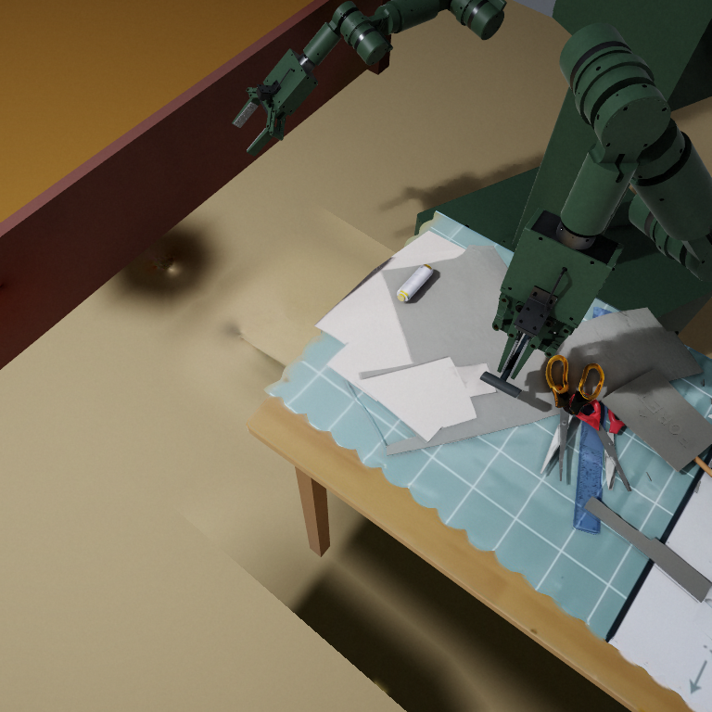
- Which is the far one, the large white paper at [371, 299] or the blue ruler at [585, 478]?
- The large white paper
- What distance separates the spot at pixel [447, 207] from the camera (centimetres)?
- 168.1 centimetres
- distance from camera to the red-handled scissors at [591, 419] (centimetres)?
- 81.6 centimetres
